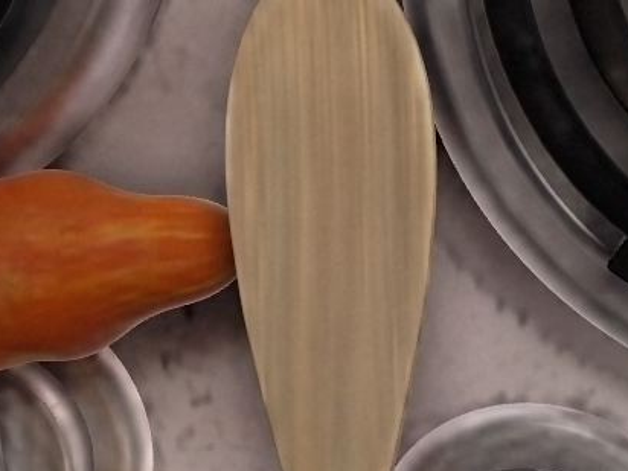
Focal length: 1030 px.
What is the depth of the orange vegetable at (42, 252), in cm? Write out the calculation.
Actual span ≈ 2.9 cm
Endpoints: (34, 170), (53, 360)
Span in the image = sqrt((53 - 34)^2 + (360 - 170)^2) = 191 px
Depth = focal length * actual span / span in the image = 1030 * 2.9 / 191 = 15.6 cm
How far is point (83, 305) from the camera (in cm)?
15.1
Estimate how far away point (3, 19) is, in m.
0.161
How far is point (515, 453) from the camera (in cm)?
15.6
